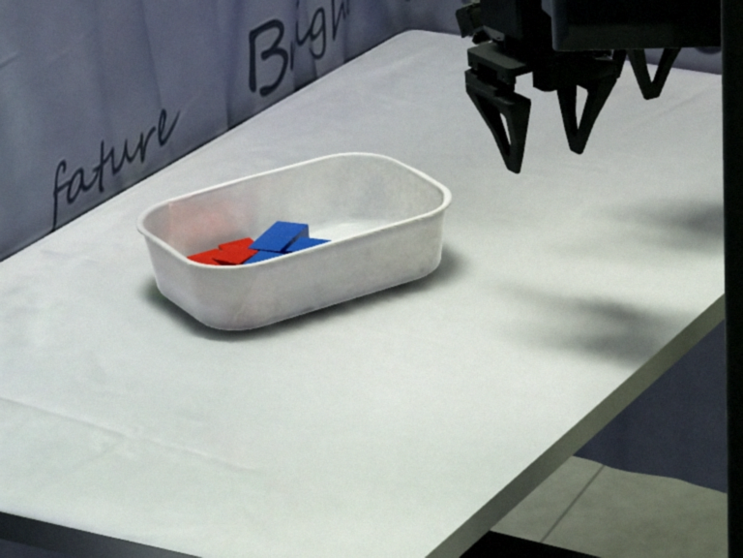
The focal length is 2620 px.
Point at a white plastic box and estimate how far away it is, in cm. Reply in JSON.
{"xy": [343, 197], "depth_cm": 242.6}
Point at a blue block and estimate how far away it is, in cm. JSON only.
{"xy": [282, 230], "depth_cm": 234.3}
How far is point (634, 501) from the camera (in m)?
3.438
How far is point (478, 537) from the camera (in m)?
1.934
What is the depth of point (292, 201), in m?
2.404
